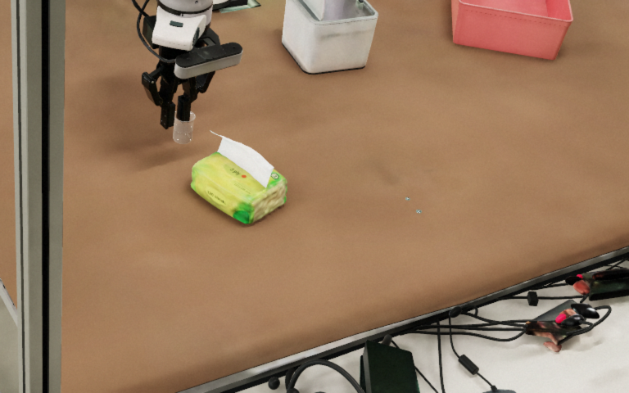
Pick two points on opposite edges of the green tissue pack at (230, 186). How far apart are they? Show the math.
Actual span ≈ 15.8 cm
Endpoints: (191, 175), (284, 203)
Apparent span = √((284 - 191)² + (203 - 175)²) = 97 px
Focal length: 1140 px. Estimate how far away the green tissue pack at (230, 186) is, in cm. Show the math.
Distance = focal length · actual span / apparent span = 1140 · 15.8 / 97 = 185.7 cm
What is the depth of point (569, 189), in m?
2.05
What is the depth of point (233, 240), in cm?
180.0
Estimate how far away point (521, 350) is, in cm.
171.2
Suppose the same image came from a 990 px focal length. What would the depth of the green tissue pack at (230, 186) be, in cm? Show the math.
Distance = focal length · actual span / apparent span = 990 · 15.8 / 97 = 161.3 cm
